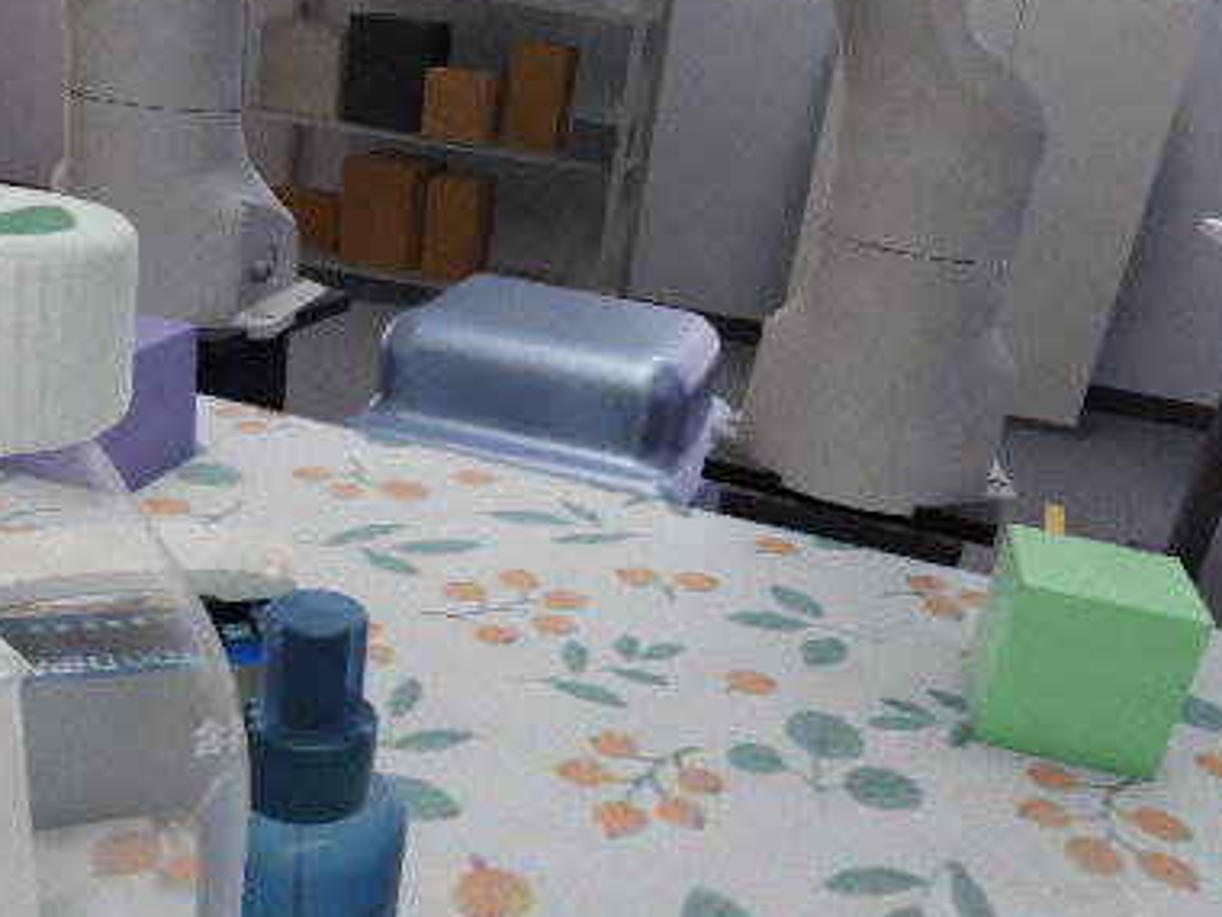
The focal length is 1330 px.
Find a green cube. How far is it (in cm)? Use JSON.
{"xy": [1117, 622], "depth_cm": 50.1}
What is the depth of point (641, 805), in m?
0.46
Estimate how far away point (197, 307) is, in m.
0.88
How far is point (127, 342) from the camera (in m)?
0.13
